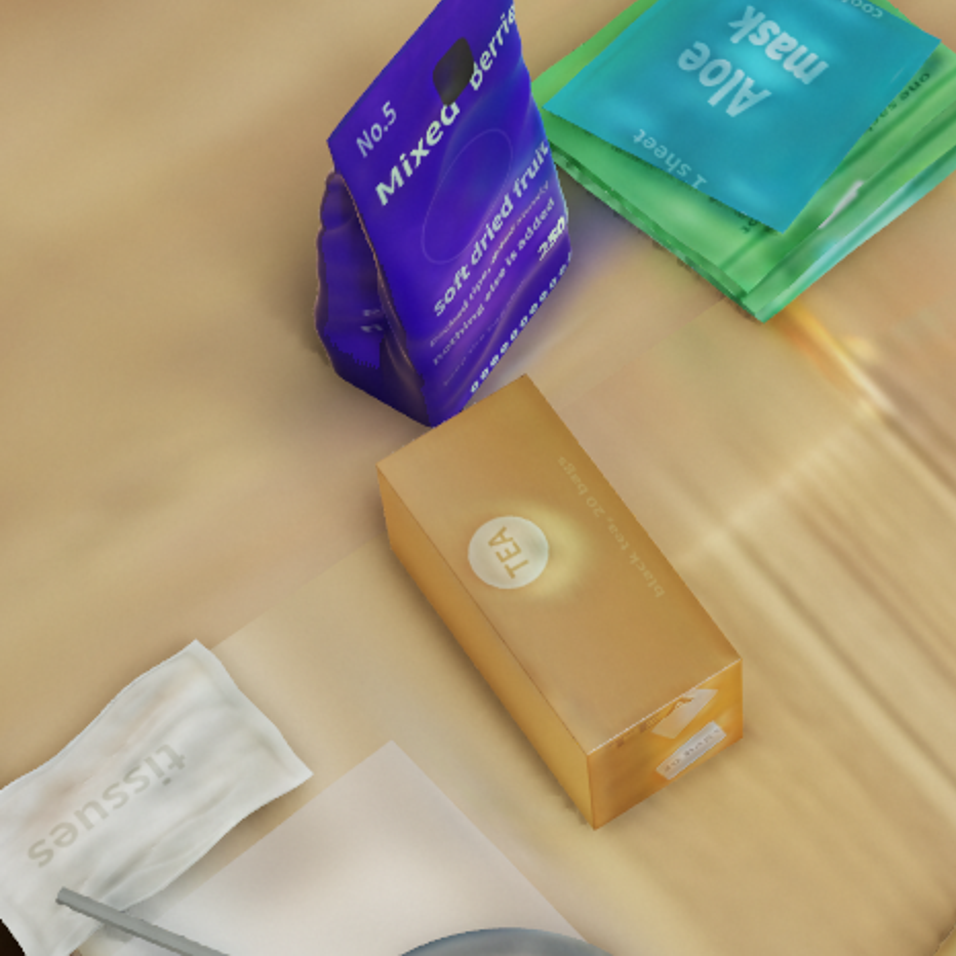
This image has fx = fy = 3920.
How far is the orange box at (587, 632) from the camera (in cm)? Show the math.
Physical span ≈ 16.3 cm
Opposite edges: (439, 426), (687, 771)
Span in pixels = √((687 − 439)² + (771 − 426)²) = 425 px
Distance = focal length × physical span ÷ span in pixels = 3920 × 16.3 ÷ 425 = 150.3 cm
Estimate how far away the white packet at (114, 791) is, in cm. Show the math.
Physical span ≈ 6.9 cm
Opposite edges: (73, 738), (178, 875)
Span in pixels = √((178 − 73)² + (875 − 738)²) = 173 px
Distance = focal length × physical span ÷ span in pixels = 3920 × 6.9 ÷ 173 = 156.3 cm
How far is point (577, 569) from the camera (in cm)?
148.3
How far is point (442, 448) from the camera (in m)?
1.510
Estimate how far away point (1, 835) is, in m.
1.496
